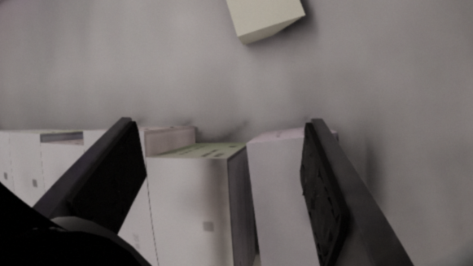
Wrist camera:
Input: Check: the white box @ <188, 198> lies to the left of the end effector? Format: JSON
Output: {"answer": true}
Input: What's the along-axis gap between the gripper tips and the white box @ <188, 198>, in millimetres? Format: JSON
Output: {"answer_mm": 21}
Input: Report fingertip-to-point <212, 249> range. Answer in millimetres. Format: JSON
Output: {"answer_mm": 68}
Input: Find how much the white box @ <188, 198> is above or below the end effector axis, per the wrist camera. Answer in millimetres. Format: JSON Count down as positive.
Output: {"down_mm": 42}
